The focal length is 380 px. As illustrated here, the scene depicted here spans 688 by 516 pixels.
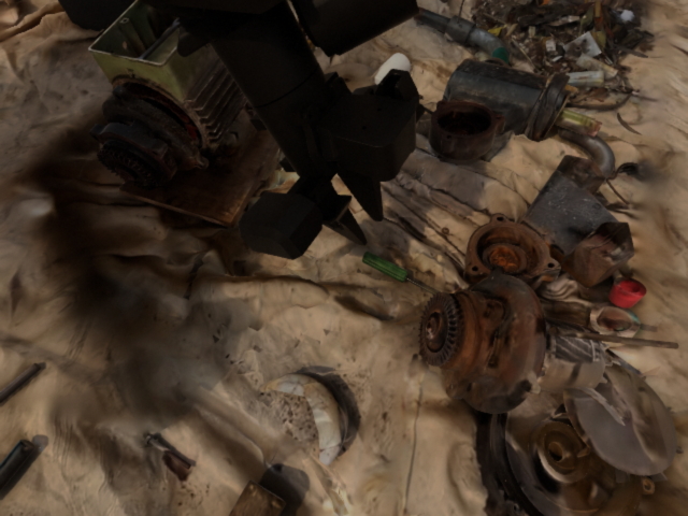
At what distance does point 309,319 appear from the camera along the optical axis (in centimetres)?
38.0

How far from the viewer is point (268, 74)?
24.3cm

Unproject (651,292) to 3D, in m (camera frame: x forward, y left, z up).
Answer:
(0.399, -0.323, -0.037)

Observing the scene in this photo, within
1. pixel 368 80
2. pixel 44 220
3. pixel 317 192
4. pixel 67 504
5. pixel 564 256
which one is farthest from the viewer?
pixel 368 80

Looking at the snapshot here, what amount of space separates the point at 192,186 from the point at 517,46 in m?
0.544

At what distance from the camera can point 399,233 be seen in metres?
0.438

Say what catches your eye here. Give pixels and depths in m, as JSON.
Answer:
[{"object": "grey disc", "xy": [645, 413], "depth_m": 0.319}, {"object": "large rusty rotor", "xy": [475, 341], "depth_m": 0.296}, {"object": "green-handled screwdriver", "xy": [389, 271], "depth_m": 0.406}, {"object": "dark rotor", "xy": [127, 138], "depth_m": 0.379}]

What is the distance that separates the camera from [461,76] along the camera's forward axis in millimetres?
509

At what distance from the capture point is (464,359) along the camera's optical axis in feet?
0.979

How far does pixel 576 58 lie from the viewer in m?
0.588

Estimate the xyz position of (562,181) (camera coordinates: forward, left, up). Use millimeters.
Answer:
(428, -246, 86)

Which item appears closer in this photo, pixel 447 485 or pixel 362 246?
pixel 447 485

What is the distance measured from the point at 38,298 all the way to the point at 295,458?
331 mm

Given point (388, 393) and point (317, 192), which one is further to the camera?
point (388, 393)

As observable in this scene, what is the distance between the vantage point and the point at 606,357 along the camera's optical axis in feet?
1.172

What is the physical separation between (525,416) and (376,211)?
22.5cm

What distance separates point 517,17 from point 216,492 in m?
0.767

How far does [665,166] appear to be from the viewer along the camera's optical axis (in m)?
0.491
